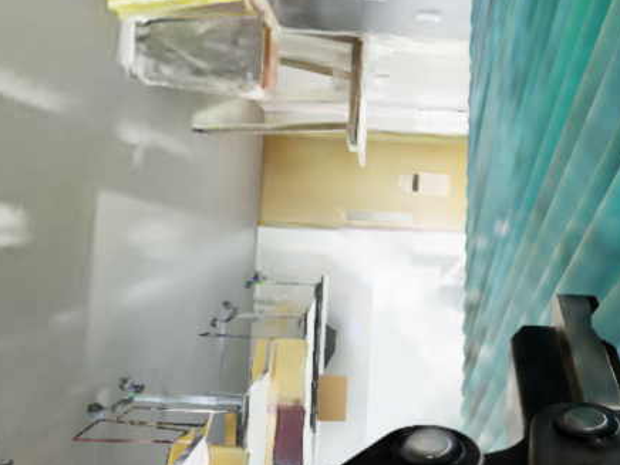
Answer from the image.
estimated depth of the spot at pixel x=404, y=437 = 11.5 cm
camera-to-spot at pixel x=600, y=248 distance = 13.9 cm
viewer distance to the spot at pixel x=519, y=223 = 25.2 cm
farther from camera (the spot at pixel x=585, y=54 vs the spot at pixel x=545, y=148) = the spot at pixel x=545, y=148
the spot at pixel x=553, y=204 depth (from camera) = 19.1 cm
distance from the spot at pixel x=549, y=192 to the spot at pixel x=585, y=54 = 4.1 cm
